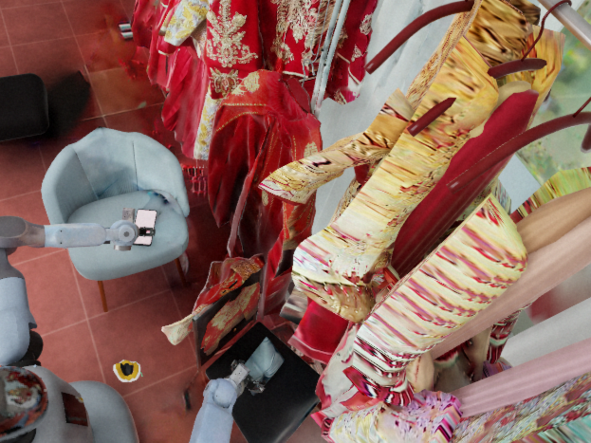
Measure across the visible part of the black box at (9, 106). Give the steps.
Physical size ≈ 38.8 cm
Opposite edges: (5, 76), (14, 138)
Size in pixels = √((14 − 5)² + (138 − 76)²) = 63 px
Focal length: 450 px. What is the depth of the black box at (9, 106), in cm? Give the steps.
Depth = focal length × physical size ÷ size in pixels = 450 × 38.8 ÷ 63 = 277.1 cm
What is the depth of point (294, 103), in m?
1.238
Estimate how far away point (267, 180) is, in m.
0.944
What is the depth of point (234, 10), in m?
1.217
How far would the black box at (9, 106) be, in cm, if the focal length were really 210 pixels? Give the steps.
Depth = focal length × physical size ÷ size in pixels = 210 × 38.8 ÷ 63 = 129.3 cm
